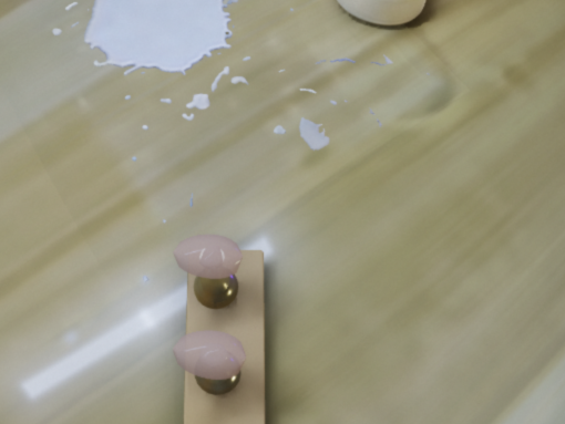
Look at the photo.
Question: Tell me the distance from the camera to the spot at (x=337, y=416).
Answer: Approximately 14.2 cm

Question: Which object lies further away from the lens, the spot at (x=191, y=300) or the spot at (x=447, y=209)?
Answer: The spot at (x=447, y=209)

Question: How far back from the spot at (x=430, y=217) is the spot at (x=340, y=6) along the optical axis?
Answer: Approximately 3.3 cm

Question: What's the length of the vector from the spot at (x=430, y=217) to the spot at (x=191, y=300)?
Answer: Approximately 7.3 cm

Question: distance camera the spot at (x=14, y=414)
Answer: Approximately 13.6 cm

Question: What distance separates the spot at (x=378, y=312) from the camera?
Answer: Approximately 15.5 cm

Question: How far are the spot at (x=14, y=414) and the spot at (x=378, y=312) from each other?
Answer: Approximately 10.1 cm

